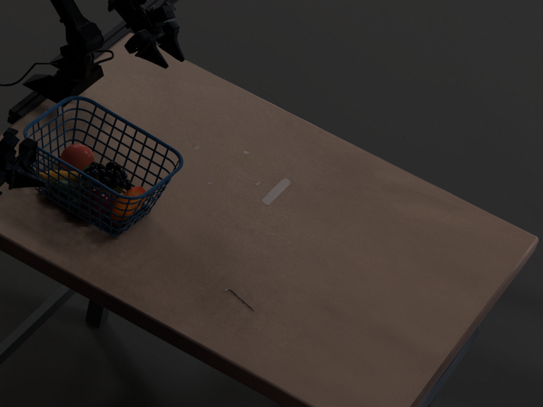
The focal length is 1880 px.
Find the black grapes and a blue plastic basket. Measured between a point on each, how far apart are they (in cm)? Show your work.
Black grapes: pixel (123, 182), depth ≈ 443.1 cm
Blue plastic basket: pixel (146, 194), depth ≈ 428.8 cm
Difference in the image plane ≈ 6.9 cm
Depth difference = 443.1 − 428.8 = 14.3 cm
Distance = √(difference in the image plane² + depth difference²) = √(6.9² + 14.3²) = 15.9 cm
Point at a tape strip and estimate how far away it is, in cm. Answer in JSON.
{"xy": [272, 194], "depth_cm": 466.3}
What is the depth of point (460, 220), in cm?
474.4
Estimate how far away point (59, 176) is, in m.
4.482
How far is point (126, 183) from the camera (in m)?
4.446
